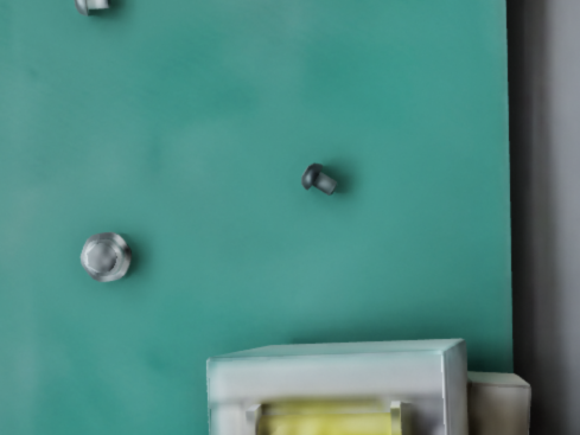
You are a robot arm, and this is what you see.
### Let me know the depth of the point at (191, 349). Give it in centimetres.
15.3 centimetres.

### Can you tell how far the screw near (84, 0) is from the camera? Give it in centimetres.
14.8 centimetres.

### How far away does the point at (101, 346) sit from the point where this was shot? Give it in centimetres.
15.3 centimetres.

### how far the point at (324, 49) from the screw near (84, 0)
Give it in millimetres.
42 millimetres.

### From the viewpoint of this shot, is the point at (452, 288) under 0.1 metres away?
No.

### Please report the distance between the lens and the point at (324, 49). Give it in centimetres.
15.2 centimetres.

